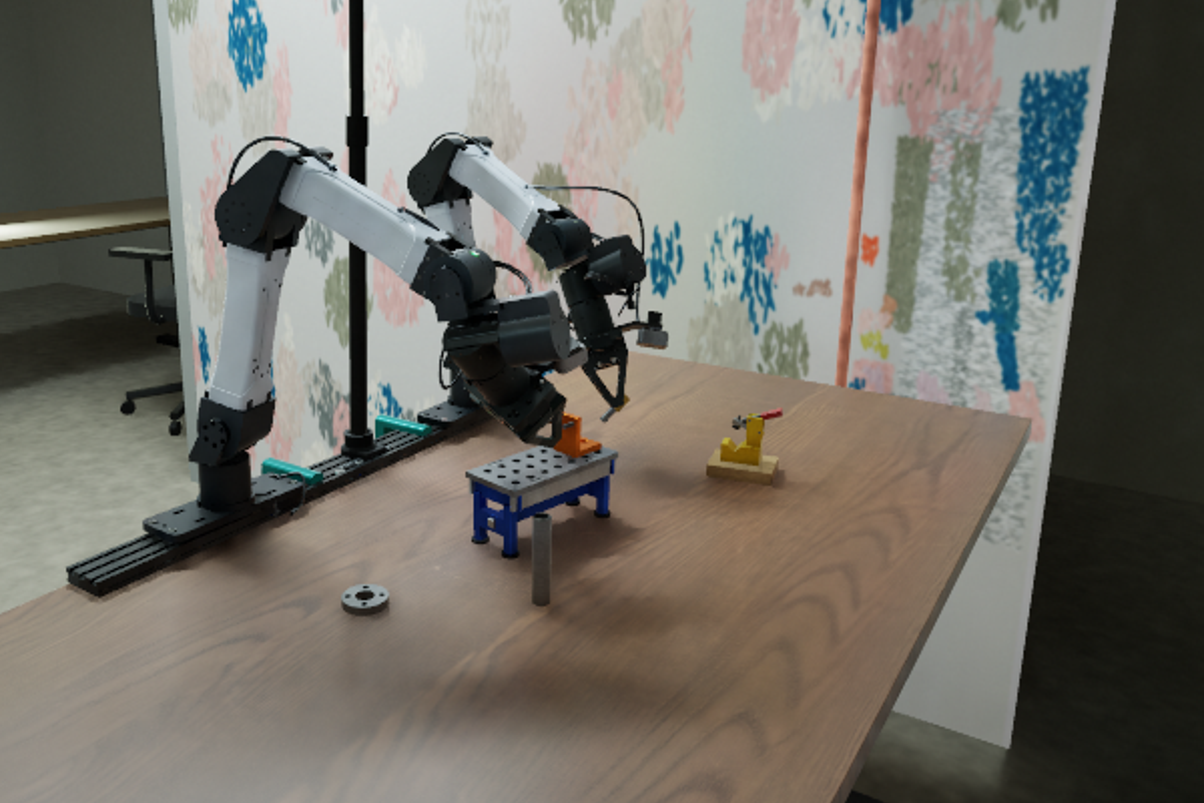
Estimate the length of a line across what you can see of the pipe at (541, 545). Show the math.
Physical span ~ 10.1 cm
Edge pixels: (541, 511), (541, 606)
Span in pixels = 606 - 511 = 95 px
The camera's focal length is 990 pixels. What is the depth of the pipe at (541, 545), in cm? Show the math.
Distance from the camera = focal length * physical span / span in pixels = 990 * 10.1 / 95 = 105.3 cm
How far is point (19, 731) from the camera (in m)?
0.843
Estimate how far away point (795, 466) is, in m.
1.436
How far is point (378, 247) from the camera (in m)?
1.044
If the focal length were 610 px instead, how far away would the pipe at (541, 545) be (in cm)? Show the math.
Distance from the camera = focal length * physical span / span in pixels = 610 * 10.1 / 95 = 64.9 cm
